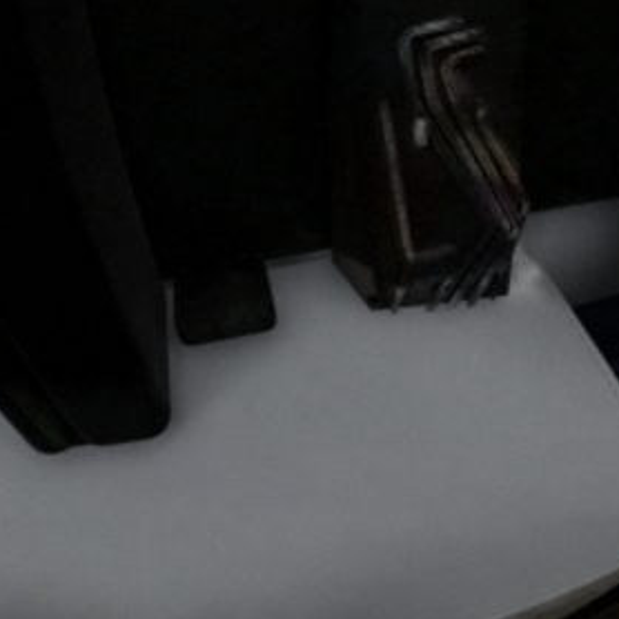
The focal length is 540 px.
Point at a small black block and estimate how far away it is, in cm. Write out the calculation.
Location: (232, 283)
Edge pixels: (173, 310), (271, 290)
Apparent span = √((271 − 173)² + (310 − 290)²) = 100 px
True span ≈ 6.3 cm
Depth = focal length × true span / apparent span = 540 × 6.3 / 100 = 34.0 cm
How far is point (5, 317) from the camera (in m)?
0.187
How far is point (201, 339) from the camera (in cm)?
31.8
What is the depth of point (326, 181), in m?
0.342
